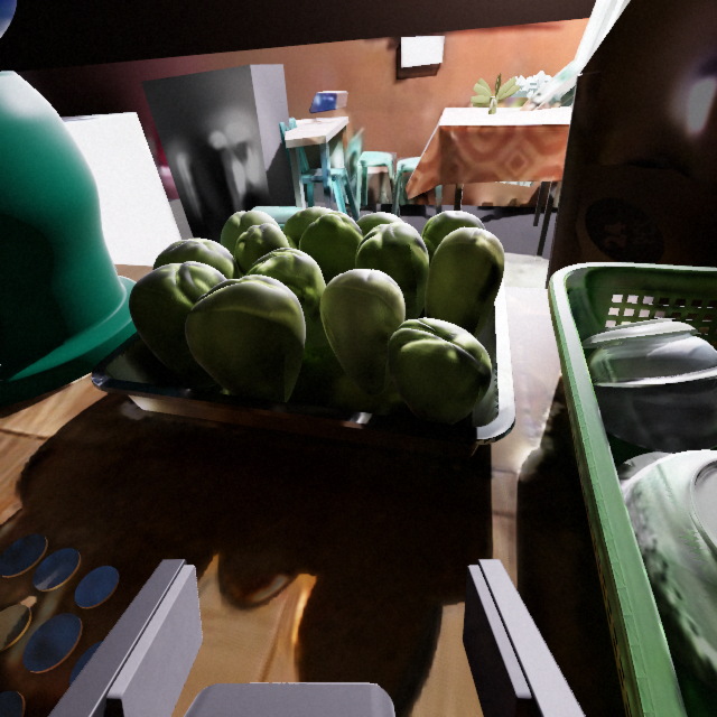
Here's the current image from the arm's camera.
The distance between the lens and the spot at (9, 276) is 33.7 centimetres.
In camera coordinates, the chayote at (441, 378) has a depth of 22.6 centimetres.
The spot at (594, 449) is at a depth of 17.6 centimetres.
The direct distance between the coin at (10, 560) and the chayote at (441, 378) works out to 29.0 centimetres.
